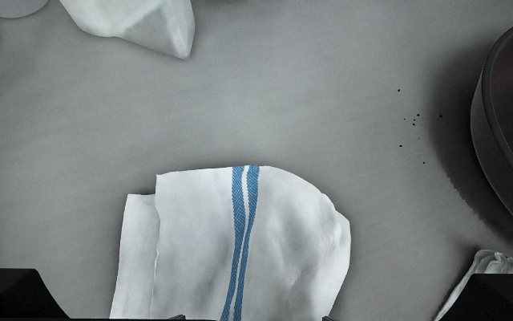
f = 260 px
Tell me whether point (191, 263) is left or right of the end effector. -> left
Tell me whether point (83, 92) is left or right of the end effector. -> left
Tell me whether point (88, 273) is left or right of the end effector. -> left
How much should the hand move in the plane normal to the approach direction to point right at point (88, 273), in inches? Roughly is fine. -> left: 5; down: 1
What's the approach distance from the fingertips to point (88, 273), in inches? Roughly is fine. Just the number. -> 3
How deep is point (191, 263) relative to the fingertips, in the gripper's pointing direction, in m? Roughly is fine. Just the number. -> 0.05
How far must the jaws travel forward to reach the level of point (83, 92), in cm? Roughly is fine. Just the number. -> 20
